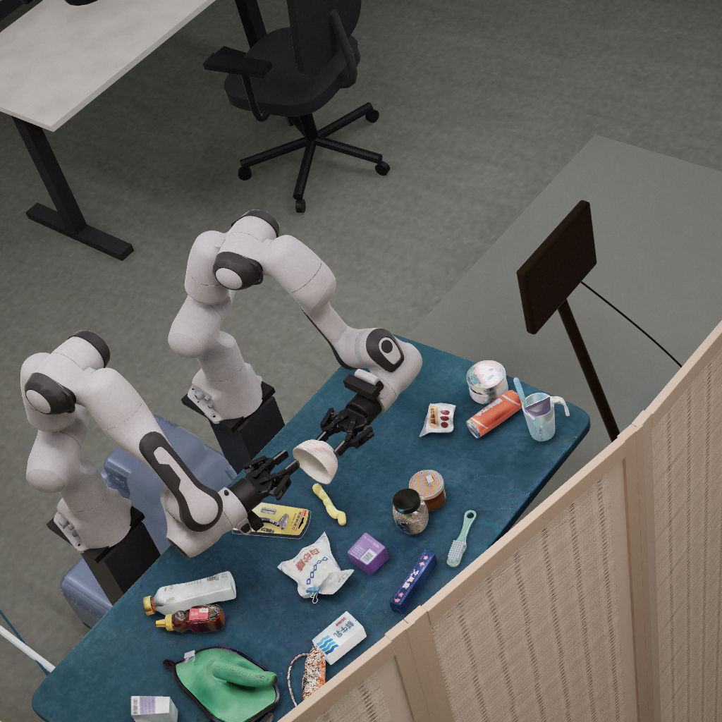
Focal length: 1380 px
Measured from the camera, the closer of the point at (x=708, y=569) and the white bag @ (x=325, y=568) is the point at (x=708, y=569).
For the reddish-brown squeeze bottle @ (x=181, y=622) versus the light stand @ (x=553, y=266), closer to the camera is the light stand.
The orange drink can @ (x=498, y=409) appears at a camera distance of 3.48 m.
The point at (x=707, y=706) sits 3.21 m from the camera.
The z-distance from the camera to the point at (x=668, y=407) is 2.20 m.
The segment joining the reddish-brown squeeze bottle @ (x=181, y=622) and the white bag @ (x=325, y=568) has a length of 0.36 m.
